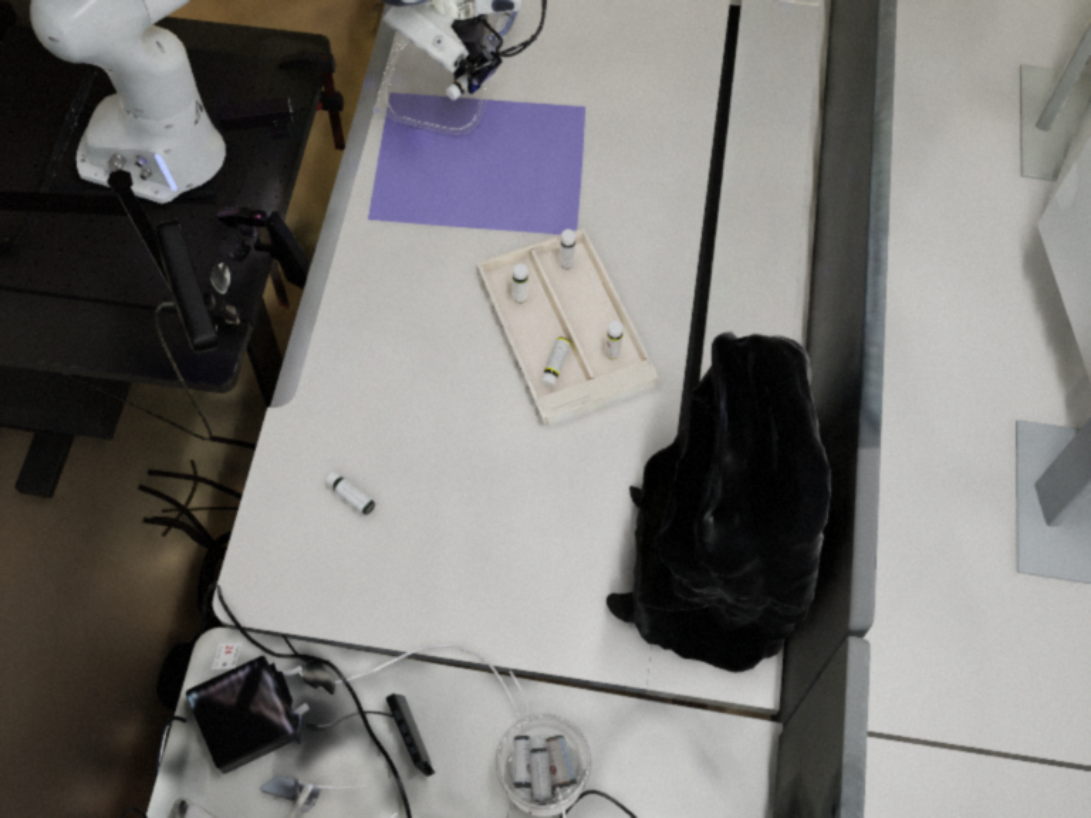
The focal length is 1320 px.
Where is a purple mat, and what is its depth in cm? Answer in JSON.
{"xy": [483, 179], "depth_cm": 211.8}
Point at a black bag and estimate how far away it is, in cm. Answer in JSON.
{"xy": [706, 570], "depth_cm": 145.8}
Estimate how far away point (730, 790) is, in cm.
168.0
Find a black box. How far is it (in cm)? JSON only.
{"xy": [236, 699], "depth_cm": 168.4}
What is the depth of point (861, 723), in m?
1.316
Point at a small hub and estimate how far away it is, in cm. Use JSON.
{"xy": [398, 705], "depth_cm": 167.7}
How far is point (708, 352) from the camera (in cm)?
198.2
